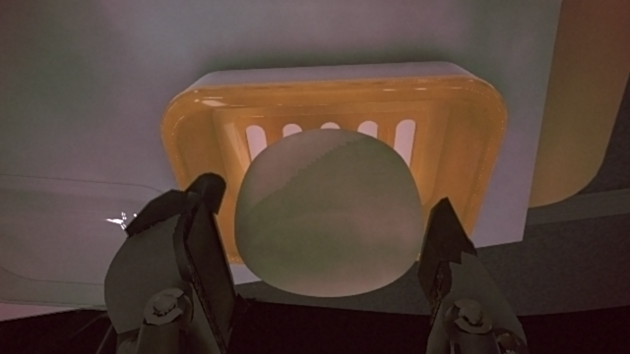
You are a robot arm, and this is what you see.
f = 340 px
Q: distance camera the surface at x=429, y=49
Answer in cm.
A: 13.9 cm
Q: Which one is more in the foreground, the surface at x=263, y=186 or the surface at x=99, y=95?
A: the surface at x=263, y=186
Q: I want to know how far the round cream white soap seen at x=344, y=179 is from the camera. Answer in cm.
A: 9.5 cm
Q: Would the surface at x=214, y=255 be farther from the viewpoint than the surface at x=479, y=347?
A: yes
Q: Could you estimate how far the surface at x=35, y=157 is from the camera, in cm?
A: 17.3 cm
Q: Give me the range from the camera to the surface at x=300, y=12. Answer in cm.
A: 13.1 cm
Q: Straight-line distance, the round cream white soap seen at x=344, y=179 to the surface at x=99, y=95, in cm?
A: 12.5 cm
